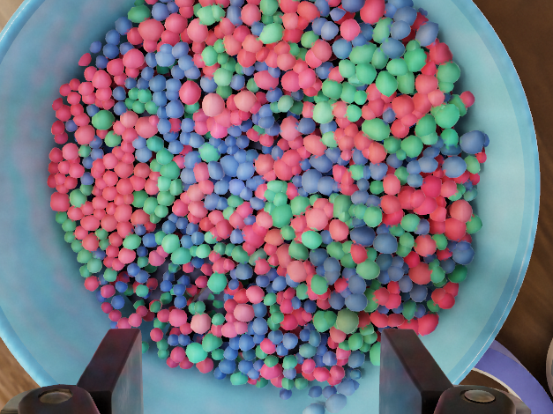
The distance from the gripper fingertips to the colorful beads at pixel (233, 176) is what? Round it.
4 inches in a straight line.
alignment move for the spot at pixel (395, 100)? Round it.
2 inches to the right and 2 inches up, then it's aligned.
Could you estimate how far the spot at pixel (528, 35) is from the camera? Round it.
The depth is 11 inches.
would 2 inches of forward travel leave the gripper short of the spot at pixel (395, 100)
yes
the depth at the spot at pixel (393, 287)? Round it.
That's 10 inches.
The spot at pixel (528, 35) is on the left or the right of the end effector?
It's right for the spot at pixel (528, 35).
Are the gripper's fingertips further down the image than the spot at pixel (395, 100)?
Yes.
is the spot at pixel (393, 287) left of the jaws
no
